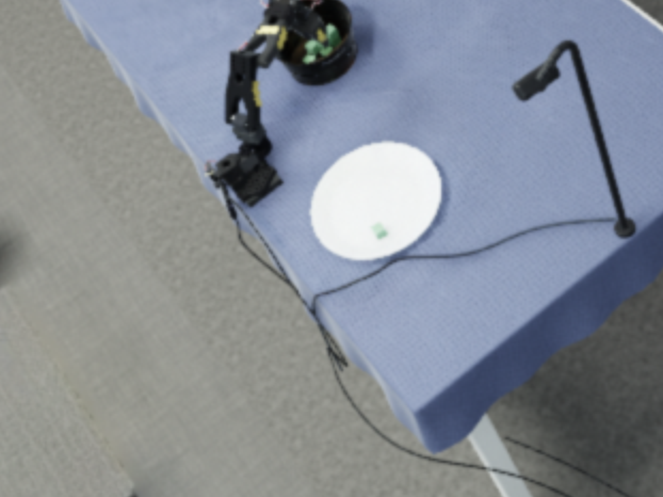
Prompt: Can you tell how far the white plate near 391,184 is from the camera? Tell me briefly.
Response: Depth: 2.50 meters.

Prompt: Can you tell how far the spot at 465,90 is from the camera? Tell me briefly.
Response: Depth: 2.56 meters.

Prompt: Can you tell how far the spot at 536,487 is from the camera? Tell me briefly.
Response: Depth: 2.89 meters.

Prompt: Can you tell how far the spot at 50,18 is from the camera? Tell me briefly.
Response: Depth: 4.16 meters.

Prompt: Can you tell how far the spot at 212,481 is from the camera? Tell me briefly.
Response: Depth: 3.15 meters.

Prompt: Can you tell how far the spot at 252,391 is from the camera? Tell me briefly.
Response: Depth: 3.24 meters.

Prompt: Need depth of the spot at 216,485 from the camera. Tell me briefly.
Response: Depth: 3.14 meters.

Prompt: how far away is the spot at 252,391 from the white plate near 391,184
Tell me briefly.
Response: Best guess: 0.92 meters.

